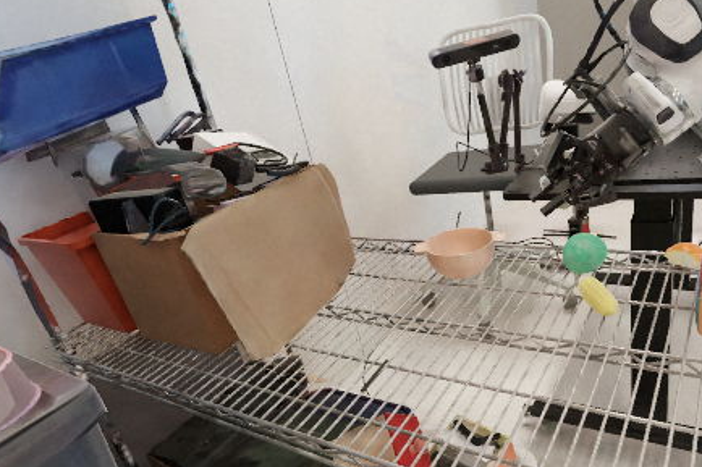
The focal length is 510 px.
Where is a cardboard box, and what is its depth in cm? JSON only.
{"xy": [204, 304], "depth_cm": 76.6}
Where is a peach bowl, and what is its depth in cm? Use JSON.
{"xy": [474, 244], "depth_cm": 92.0}
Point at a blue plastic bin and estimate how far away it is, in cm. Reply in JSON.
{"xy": [67, 75], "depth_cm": 85.5}
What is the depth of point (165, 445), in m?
1.19
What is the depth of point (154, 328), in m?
0.87
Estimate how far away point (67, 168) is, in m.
0.96
